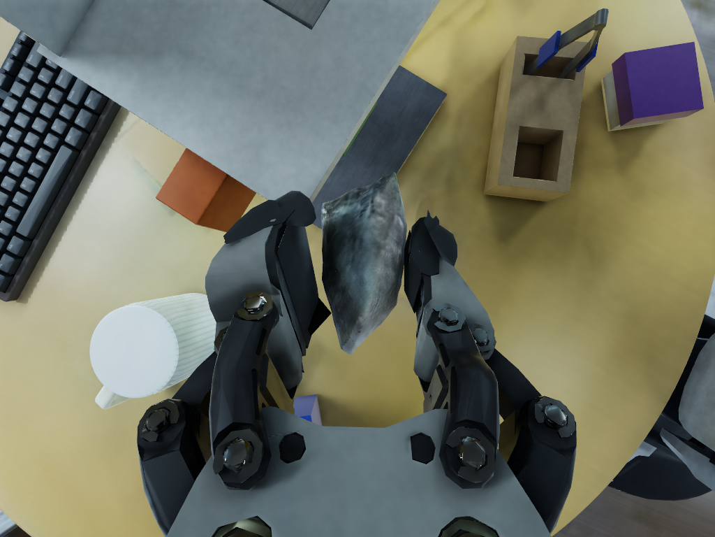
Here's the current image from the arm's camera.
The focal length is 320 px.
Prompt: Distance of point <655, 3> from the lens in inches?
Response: 13.8 inches.

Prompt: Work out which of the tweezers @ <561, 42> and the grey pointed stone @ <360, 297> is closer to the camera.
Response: The grey pointed stone.

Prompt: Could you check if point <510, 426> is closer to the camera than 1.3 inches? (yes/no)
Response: No.

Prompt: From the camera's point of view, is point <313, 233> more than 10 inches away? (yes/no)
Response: Yes.

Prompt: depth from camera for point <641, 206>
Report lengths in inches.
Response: 13.8 inches.

